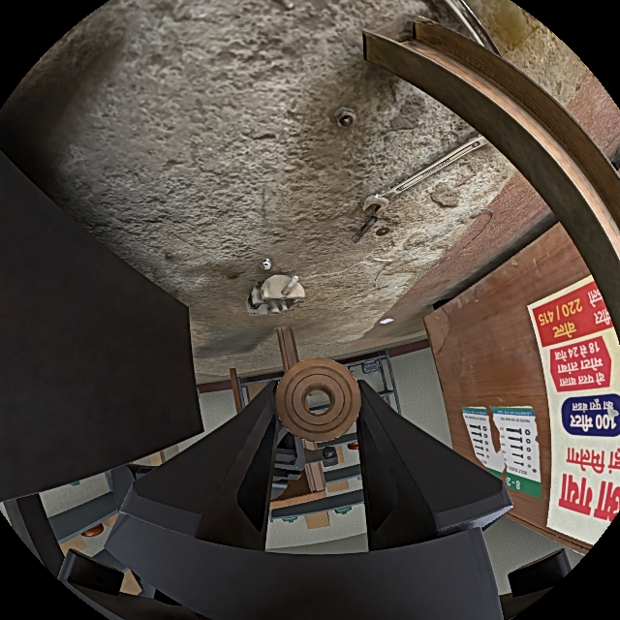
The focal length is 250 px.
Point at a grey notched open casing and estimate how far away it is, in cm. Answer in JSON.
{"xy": [263, 290], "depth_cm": 43.4}
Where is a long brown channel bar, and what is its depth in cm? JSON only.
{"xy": [440, 66], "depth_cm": 7.2}
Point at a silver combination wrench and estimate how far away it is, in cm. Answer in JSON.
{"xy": [444, 160], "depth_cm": 22.1}
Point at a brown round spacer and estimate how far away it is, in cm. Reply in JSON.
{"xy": [334, 384], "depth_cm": 9.4}
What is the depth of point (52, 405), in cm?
10.0
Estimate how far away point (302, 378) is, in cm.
9.6
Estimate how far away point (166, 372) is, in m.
0.281
